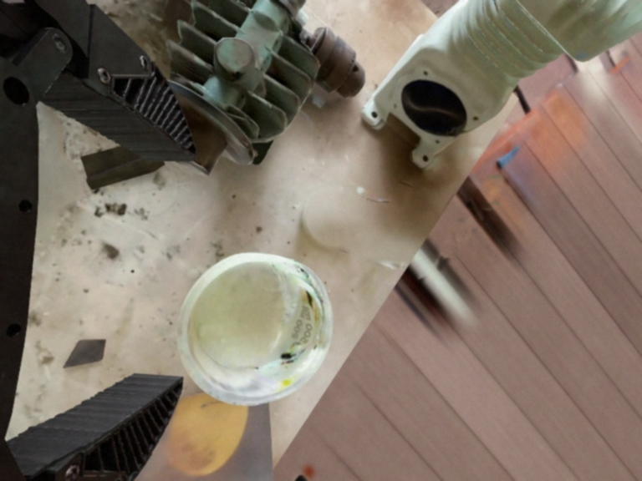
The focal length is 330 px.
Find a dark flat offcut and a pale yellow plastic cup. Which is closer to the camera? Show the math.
Dark flat offcut: pixel (84, 356), depth ~ 32.4 cm
Pale yellow plastic cup: pixel (284, 316), depth ~ 25.8 cm
Depths: 25.8 < 32.4
Closer: pale yellow plastic cup
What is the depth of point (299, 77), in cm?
27.0
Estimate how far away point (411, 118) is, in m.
0.39
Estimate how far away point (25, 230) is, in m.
0.07
